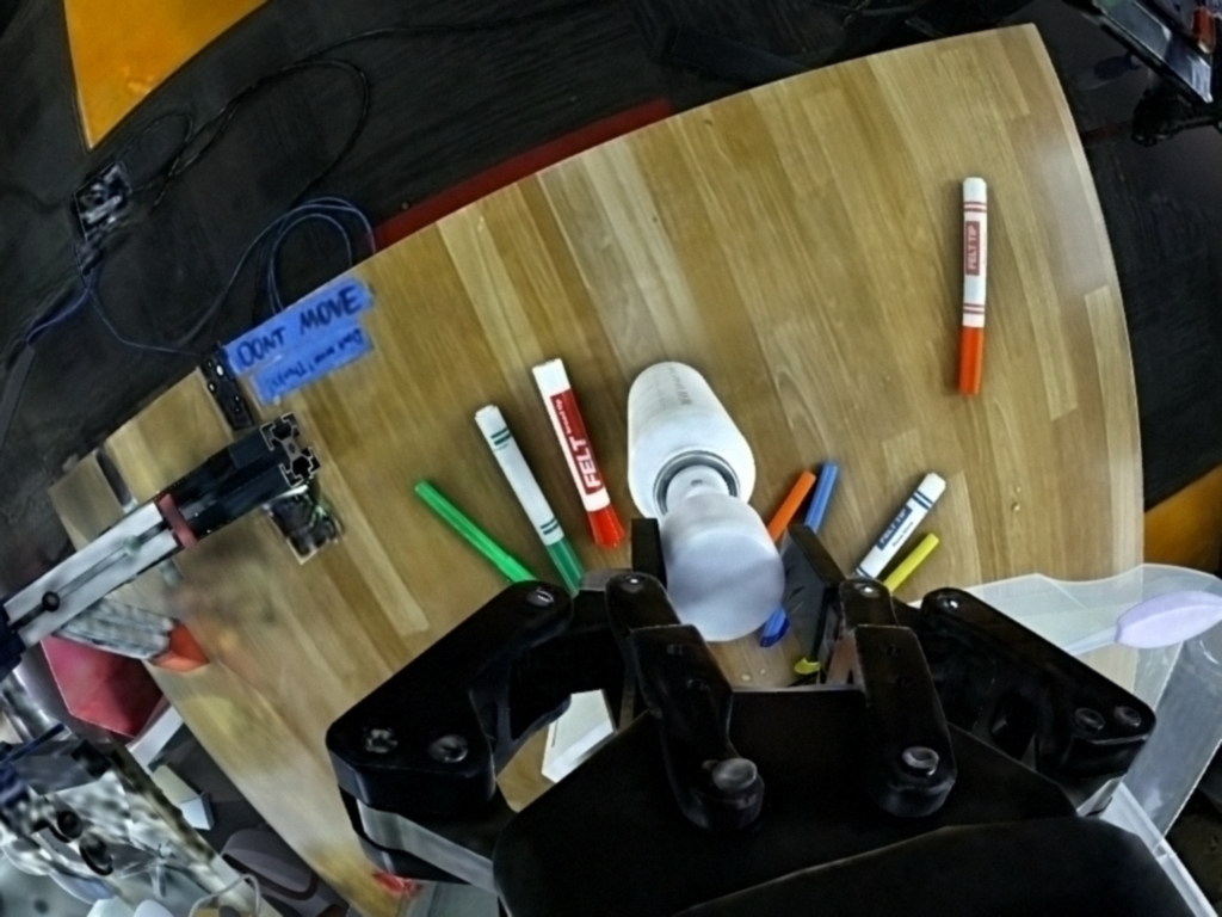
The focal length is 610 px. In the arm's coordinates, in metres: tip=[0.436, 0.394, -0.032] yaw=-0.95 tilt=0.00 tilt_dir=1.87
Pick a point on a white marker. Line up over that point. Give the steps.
White marker: pixel (934, 488)
Going straight down, the gripper lands at: (701, 505)
Error right in the picture ≈ 0.177 m
Error up in the picture ≈ -0.043 m, ignoring height (the point only appears above the landing spot because of the viewpoint)
Picture right, in the arm's axes = (cos(yaw), sin(yaw)) = (cos(-0.95), sin(-0.95)) = (0.582, -0.813)
Picture up, in the arm's axes = (-sin(yaw), cos(yaw)) = (0.813, 0.582)
Move = error right * picture right + error up * picture up = 0.177 * (0.582, -0.813) + (-0.043) * (0.813, 0.582) = (0.068, -0.169) m
New position = tip + move = (0.436, 0.394) + (0.068, -0.169) = (0.504, 0.225) m
Length of the move = sqrt(0.068^2 + (-0.169)^2) = 0.182 m
Lined up before moving (within 0.02 m)? 0.182 >= 0.02, so no
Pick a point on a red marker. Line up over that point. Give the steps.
Red marker: pixel (563, 402)
Going straight down, the gripper lands at: (701, 505)
Error right in the picture ≈ -0.063 m
Error up in the picture ≈ 0.000 m
Picture right, in the arm's axes = (cos(yaw), sin(yaw)) = (cos(-0.95), sin(-0.95)) = (0.582, -0.813)
Picture up, in the arm's axes = (-sin(yaw), cos(yaw)) = (0.813, 0.582)
Move = error right * picture right + error up * picture up = -0.063 * (0.582, -0.813) + 0.000 * (0.813, 0.582) = (-0.037, 0.051) m
New position = tip + move = (0.436, 0.394) + (-0.037, 0.051) = (0.399, 0.445) m
Length of the move = sqrt((-0.037)^2 + 0.051^2) = 0.063 m
Lined up before moving (within 0.02 m)? 0.063 >= 0.02, so no
